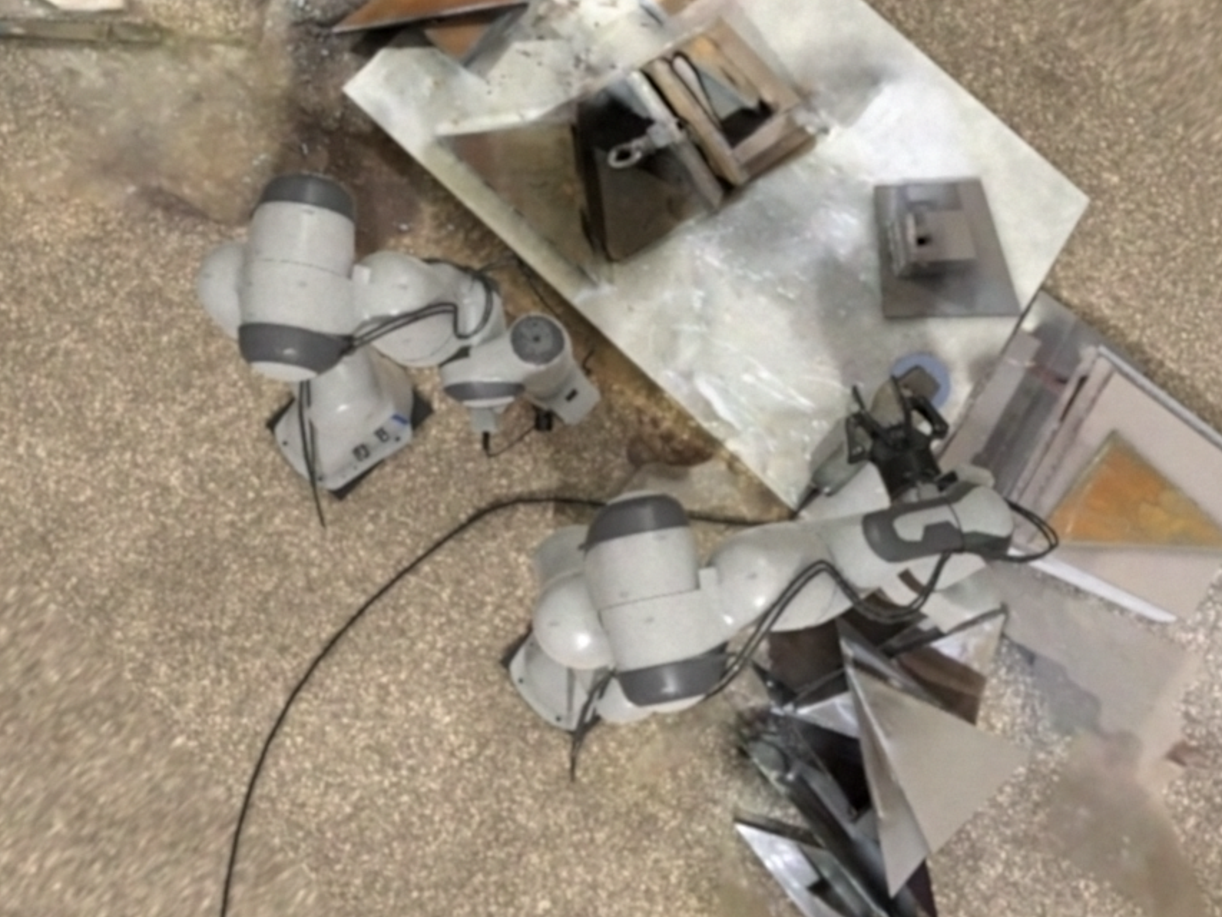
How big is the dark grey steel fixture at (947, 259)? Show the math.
Real size ≈ 22.4 cm
Edge pixels: (944, 182), (950, 317)
Apparent size = sqrt((950 - 944)^2 + (317 - 182)^2) = 135 px
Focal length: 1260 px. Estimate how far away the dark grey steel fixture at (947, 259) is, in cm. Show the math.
Depth = focal length * real size / apparent size = 1260 * 22.4 / 135 = 209.1 cm
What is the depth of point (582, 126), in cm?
195.1
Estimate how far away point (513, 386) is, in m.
1.645
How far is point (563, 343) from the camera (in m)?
1.620
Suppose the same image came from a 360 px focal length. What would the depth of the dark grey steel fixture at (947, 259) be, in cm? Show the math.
Depth = focal length * real size / apparent size = 360 * 22.4 / 135 = 59.7 cm
